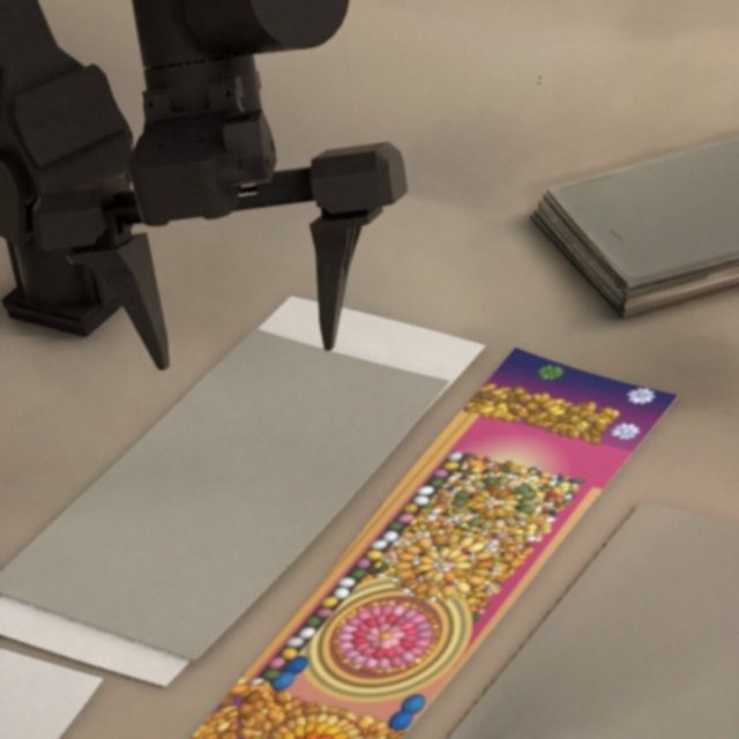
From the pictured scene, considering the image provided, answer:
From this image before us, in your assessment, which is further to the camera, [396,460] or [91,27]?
[91,27]

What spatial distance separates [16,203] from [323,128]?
323mm

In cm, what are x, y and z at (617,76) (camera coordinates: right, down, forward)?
(17.6, -20.8, 154.3)

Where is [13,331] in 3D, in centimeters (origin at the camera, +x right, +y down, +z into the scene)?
(-22.1, -2.3, 134.3)

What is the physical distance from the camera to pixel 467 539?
1.124 m

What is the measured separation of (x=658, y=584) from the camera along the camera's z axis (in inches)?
42.34

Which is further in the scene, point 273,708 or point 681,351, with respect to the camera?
point 681,351

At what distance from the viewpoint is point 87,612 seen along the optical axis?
1103 mm

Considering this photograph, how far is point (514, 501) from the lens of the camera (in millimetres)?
1146

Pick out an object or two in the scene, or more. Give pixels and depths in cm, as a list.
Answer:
- purple orange printed card (396, 636): 106.7 cm

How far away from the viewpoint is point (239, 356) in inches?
50.61

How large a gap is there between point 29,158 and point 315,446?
0.236 m

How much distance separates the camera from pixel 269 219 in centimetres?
142.5

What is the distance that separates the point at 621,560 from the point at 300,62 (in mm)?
639

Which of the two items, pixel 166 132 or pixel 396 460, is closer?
pixel 166 132

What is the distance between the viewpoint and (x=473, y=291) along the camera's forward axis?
1.326 meters

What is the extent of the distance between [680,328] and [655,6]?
441 mm

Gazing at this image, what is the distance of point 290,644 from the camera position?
1.070m
